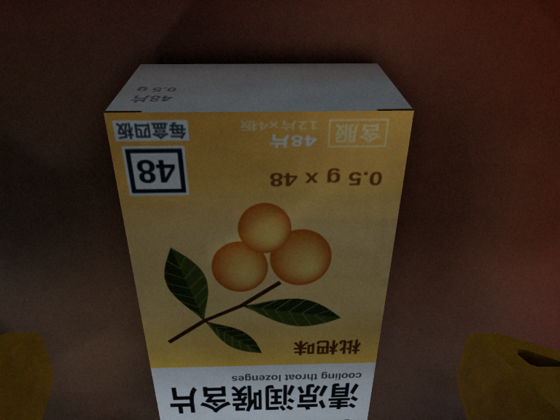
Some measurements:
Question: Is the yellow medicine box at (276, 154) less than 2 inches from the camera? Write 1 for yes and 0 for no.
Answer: 0

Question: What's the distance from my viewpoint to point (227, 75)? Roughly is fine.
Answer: It's roughly 4 inches from the lens.

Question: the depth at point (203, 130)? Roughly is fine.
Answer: I'd estimate 3 inches.

